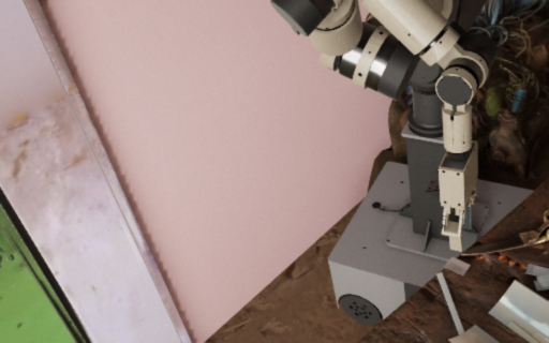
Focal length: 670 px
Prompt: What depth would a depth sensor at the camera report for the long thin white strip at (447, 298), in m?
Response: 1.19 meters, roughly.

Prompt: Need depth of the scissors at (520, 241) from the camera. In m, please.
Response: Roughly 1.25 meters.

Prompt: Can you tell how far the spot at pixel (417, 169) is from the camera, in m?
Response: The spot at pixel (417, 169) sits about 1.92 meters away.

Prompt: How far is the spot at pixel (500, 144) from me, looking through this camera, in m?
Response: About 2.56 meters.

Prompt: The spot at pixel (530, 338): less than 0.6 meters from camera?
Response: no

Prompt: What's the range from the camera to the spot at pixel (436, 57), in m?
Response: Around 0.99 meters.

